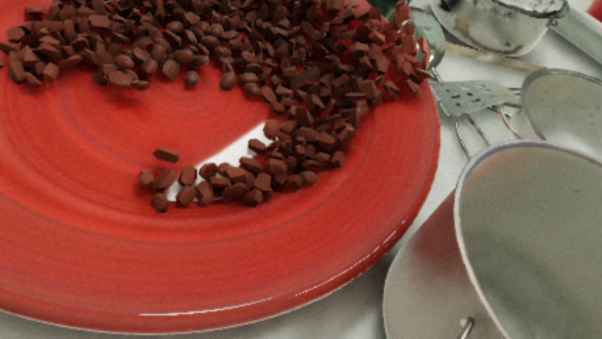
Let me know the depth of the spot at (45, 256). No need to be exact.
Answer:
Around 13 centimetres.
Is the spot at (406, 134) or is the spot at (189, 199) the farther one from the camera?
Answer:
The spot at (406, 134).
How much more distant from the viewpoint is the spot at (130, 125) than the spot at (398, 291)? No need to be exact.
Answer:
Around 4 centimetres.
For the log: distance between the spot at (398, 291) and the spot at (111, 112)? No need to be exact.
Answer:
Around 15 centimetres.
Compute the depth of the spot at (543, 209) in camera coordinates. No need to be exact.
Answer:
Around 17 centimetres.
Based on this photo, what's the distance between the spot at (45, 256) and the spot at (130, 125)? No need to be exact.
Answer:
Around 8 centimetres.
